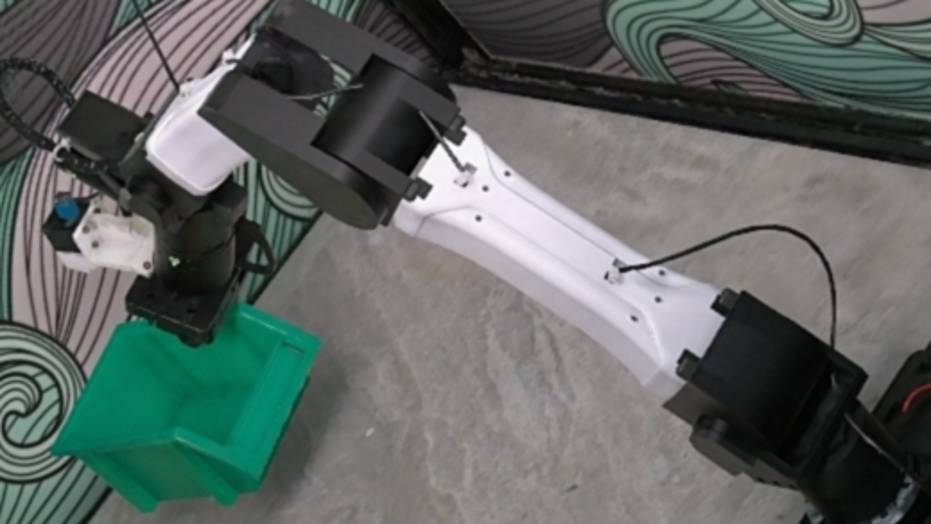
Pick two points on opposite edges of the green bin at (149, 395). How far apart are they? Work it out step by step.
True size ≈ 17.4 cm
Edges: (136, 507), (238, 301)
Size in the image = √((238 − 136)² + (507 − 301)²) = 230 px
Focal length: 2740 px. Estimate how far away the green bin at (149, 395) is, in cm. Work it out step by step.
Depth = focal length × true size ÷ size in the image = 2740 × 17.4 ÷ 230 = 207.3 cm
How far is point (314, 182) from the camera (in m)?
1.599
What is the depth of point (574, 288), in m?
1.577
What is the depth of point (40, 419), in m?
2.219
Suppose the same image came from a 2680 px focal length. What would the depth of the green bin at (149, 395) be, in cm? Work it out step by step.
Depth = focal length × true size ÷ size in the image = 2680 × 17.4 ÷ 230 = 202.7 cm
